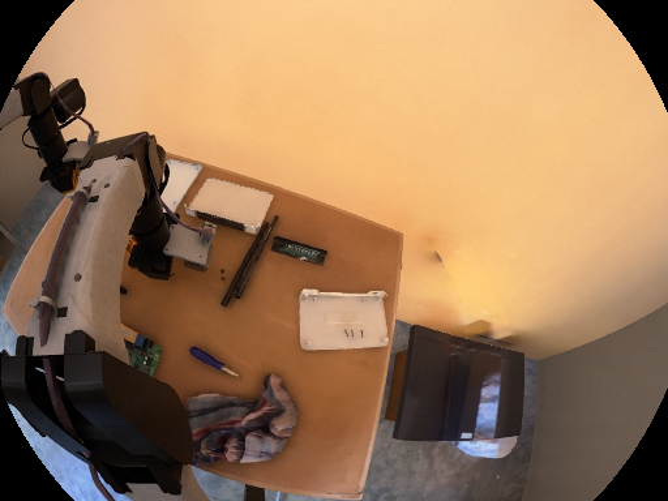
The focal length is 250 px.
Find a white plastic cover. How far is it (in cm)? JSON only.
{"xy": [329, 330], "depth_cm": 43.0}
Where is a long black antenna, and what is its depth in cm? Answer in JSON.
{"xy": [245, 258], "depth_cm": 44.4}
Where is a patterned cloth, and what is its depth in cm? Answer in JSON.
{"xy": [218, 437], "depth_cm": 26.9}
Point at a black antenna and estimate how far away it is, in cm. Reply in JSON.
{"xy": [244, 278], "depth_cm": 42.4}
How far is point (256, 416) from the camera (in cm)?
29.1
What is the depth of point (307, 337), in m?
0.41
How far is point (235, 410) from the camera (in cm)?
30.0
